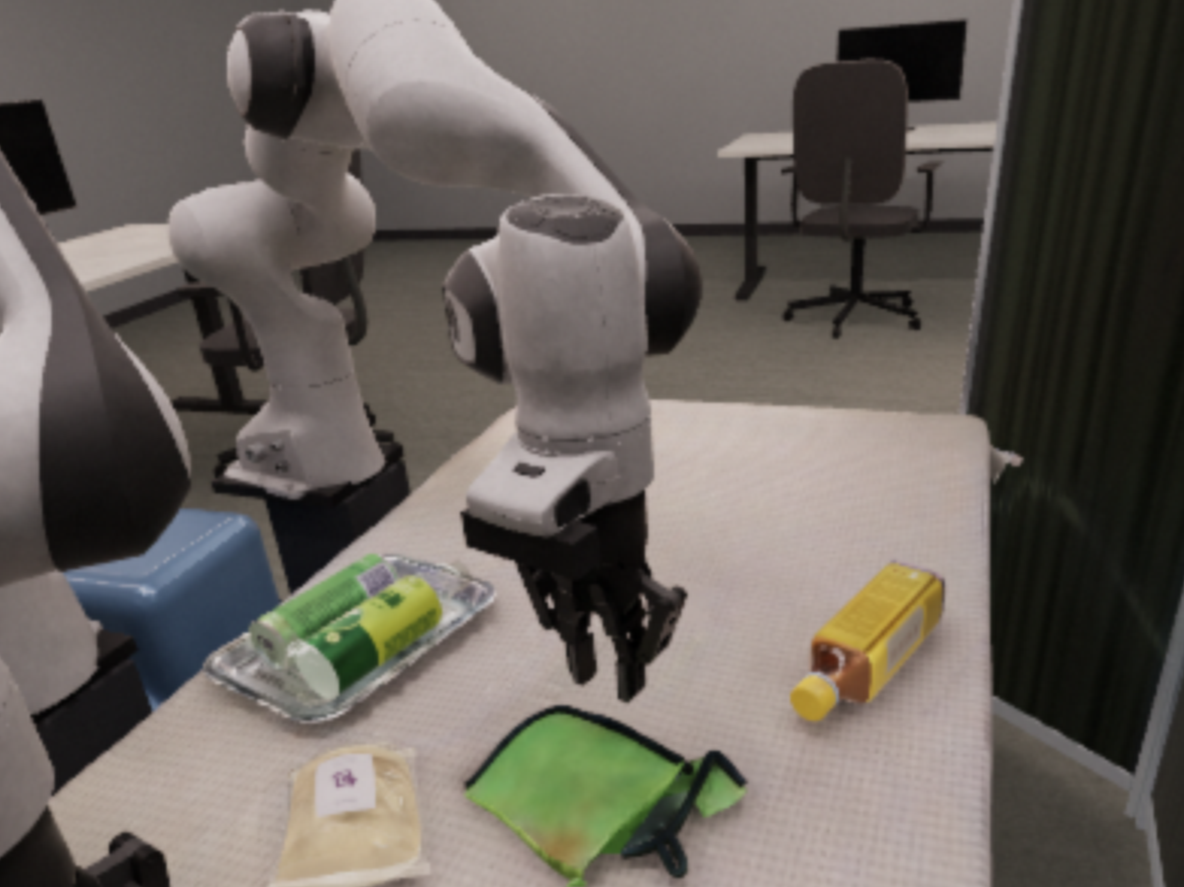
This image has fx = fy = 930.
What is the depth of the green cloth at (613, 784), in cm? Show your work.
Physical size: about 12.3 cm
Opposite edges: (543, 862), (653, 741)
Apparent size = sqrt((653 - 543)^2 + (862 - 741)^2) = 164 px
Depth = focal length * physical size / apparent size = 930 * 12.3 / 164 = 69.8 cm
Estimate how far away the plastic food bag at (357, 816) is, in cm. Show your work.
Physical size: about 9.9 cm
Opposite edges: (281, 827), (420, 808)
Apparent size = sqrt((420 - 281)^2 + (827 - 808)^2) = 140 px
Depth = focal length * physical size / apparent size = 930 * 9.9 / 140 = 65.8 cm
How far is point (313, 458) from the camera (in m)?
1.221
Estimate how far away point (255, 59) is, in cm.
78.9
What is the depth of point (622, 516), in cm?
59.9
